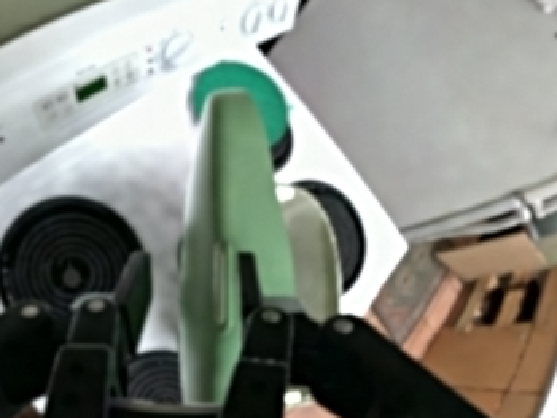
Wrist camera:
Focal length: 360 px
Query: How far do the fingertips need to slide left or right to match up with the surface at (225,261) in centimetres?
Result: Right 1.1 centimetres.
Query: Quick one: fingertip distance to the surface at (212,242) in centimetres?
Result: Roughly 3.5 centimetres.
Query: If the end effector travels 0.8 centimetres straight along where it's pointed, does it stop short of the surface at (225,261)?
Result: Yes.
